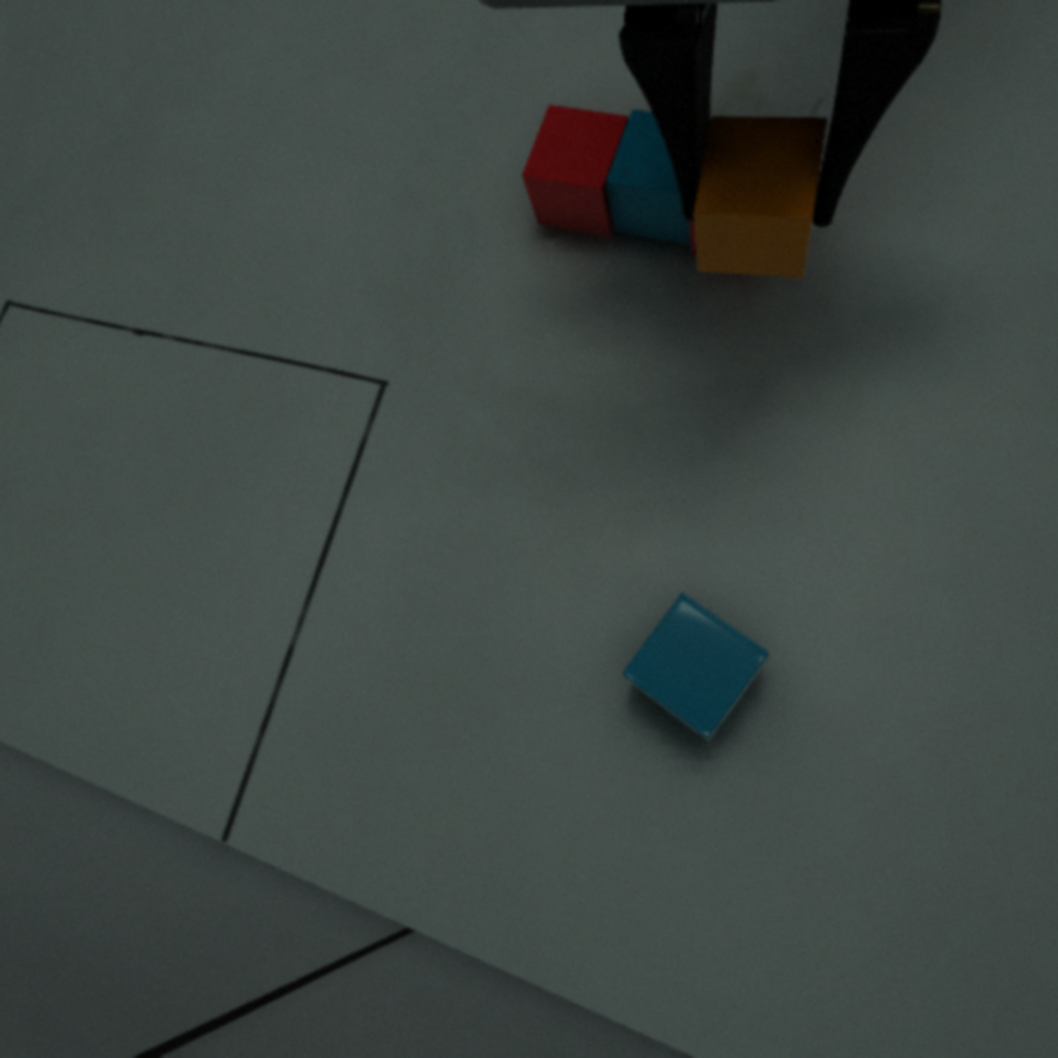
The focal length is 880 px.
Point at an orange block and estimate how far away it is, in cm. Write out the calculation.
Location: (744, 181)
Endpoints: (698, 185), (815, 202)
Apparent size = sqrt((815 - 698)^2 + (202 - 185)^2) = 118 px
True size: about 4.0 cm
Distance from the camera = focal length * true size / apparent size = 880 * 4.0 / 118 = 29.8 cm
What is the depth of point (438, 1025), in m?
0.280
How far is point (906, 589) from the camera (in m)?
0.359
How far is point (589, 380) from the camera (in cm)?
41.5
